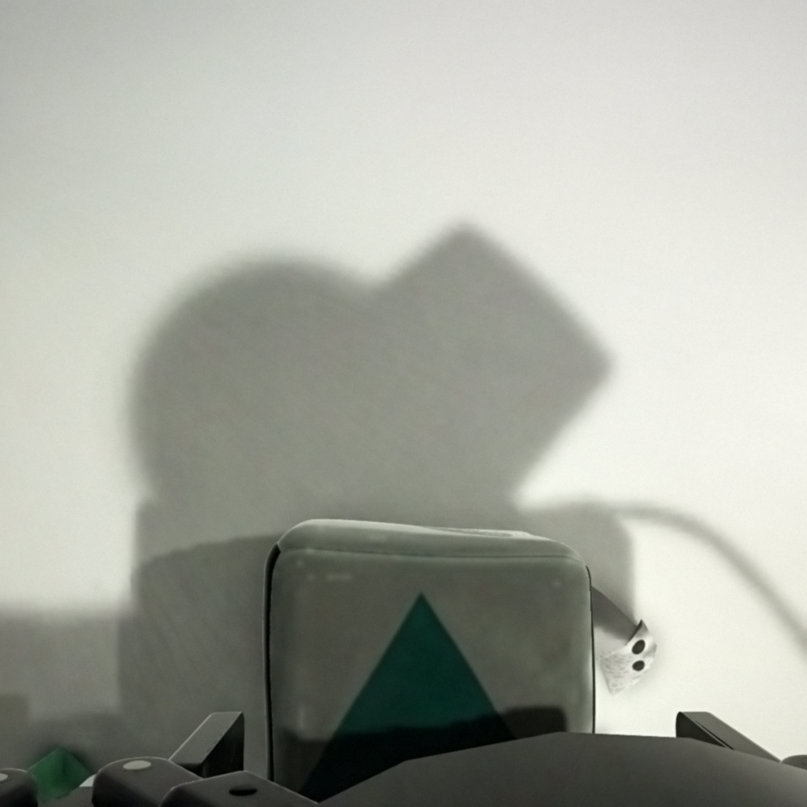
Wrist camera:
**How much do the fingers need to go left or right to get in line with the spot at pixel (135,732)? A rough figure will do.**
10 centimetres to the left

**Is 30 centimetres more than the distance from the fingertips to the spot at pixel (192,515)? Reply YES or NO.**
YES

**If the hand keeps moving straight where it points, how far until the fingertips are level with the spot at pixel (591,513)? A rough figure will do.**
about 10 centimetres

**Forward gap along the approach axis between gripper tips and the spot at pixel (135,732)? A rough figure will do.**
about 10 centimetres

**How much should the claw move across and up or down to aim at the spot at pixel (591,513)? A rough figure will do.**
5 centimetres to the right; 5 centimetres up

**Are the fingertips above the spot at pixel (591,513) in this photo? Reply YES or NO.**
NO

